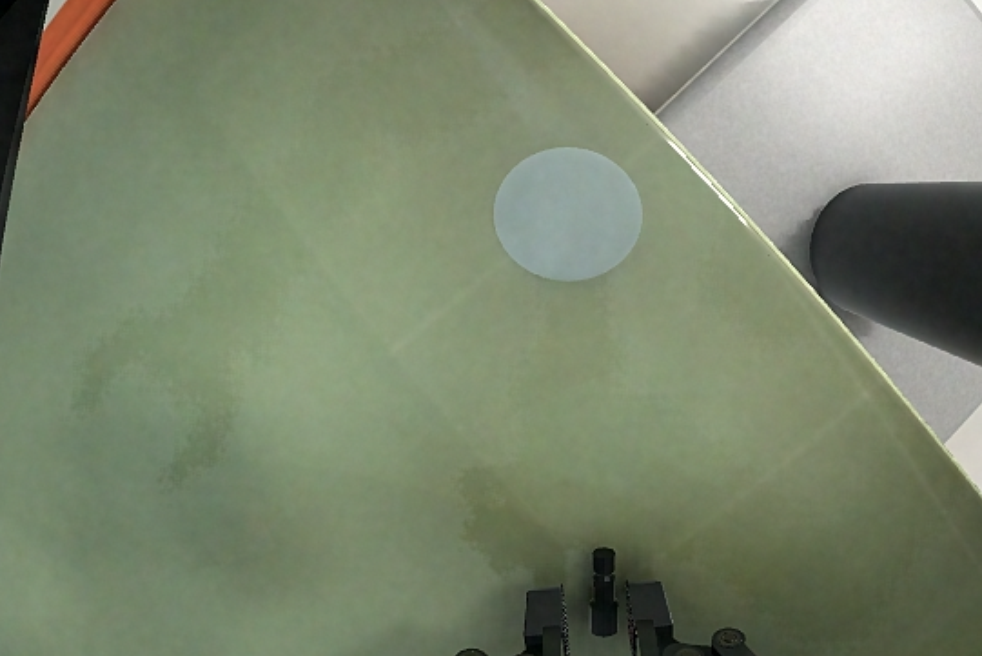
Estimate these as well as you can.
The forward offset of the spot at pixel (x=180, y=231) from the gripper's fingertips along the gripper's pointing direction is 2 cm.
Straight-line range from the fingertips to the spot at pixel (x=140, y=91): 17 cm.
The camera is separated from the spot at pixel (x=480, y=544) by 17 cm.
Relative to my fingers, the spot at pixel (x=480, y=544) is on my left.
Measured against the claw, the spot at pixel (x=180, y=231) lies left.
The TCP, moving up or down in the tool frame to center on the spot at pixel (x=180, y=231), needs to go 9 cm up.
